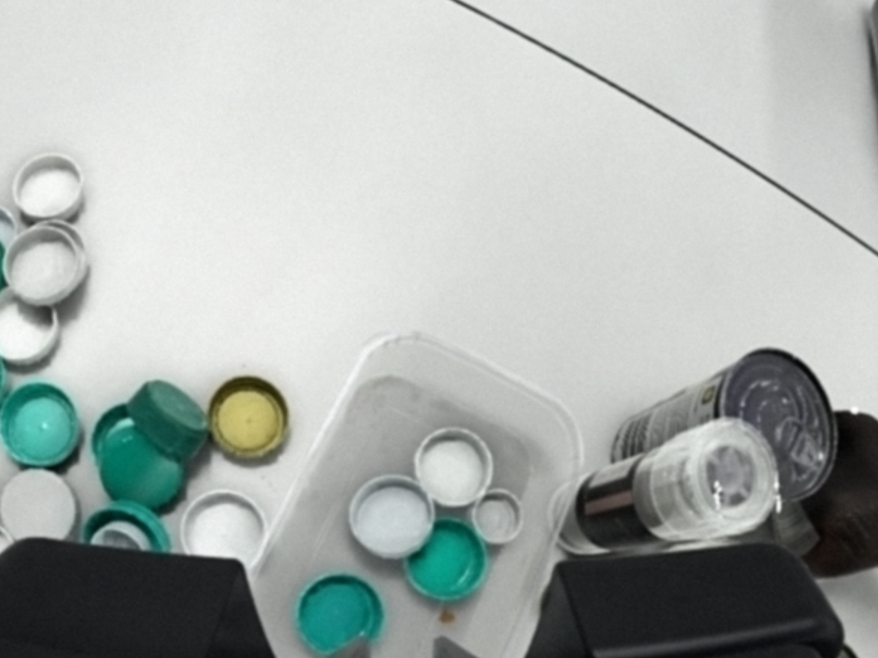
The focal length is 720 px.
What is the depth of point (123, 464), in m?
0.292
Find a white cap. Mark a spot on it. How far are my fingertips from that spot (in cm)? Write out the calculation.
Where the fingertips would meet: at (402, 651), depth ≈ 14.2 cm
White cap: at (441, 473), depth ≈ 35.4 cm
Ahead = object depth - fingertip depth = 35.4 - 14.2 = 21.2 cm
Right of the fingertips ≈ 1.2 cm
Down from the fingertips ≈ 2.4 cm
Distance = √(ahead² + right² + down²) = √(21.2² + 1.2² + 2.4²) = 21.4 cm
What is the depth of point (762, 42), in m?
0.617
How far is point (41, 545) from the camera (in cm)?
4.5
